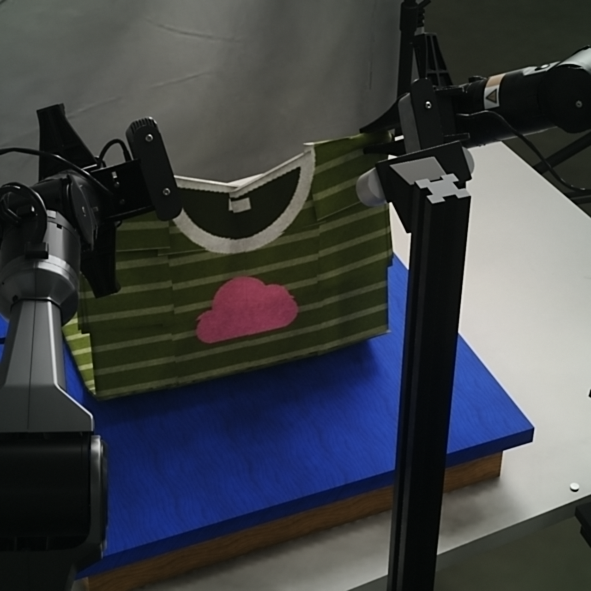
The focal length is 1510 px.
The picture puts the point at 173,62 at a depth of 234 cm.
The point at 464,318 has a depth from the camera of 176 cm.
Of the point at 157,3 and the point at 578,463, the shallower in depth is the point at 578,463.
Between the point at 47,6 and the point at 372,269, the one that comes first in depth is the point at 372,269.
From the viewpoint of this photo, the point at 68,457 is 92 cm away.
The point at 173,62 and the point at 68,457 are 149 cm apart.
